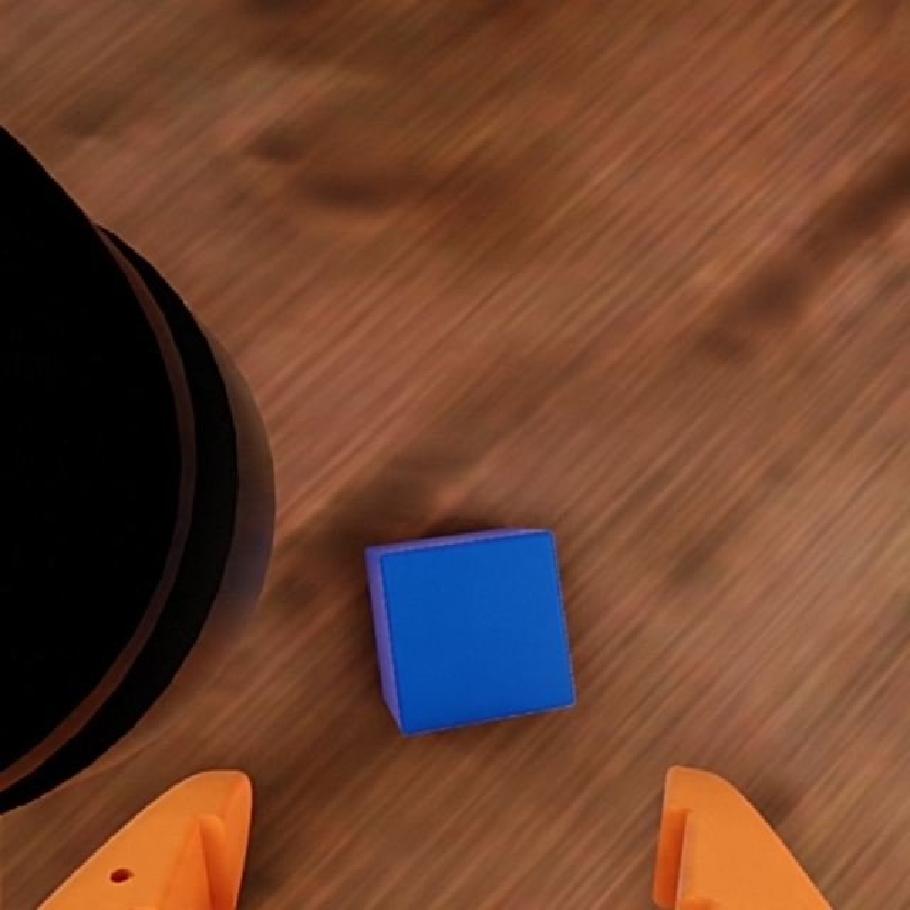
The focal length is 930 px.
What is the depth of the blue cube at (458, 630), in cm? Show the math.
Real span ≈ 2.2 cm
Endpoints: (376, 642), (564, 616)
Span in the image = √((564 - 376)² + (642 - 616)²) = 190 px
Distance = focal length · real span / span in the image = 930 · 2.2 / 190 = 10.8 cm
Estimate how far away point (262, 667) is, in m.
0.11
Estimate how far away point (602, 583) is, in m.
0.12
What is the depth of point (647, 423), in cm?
12.4
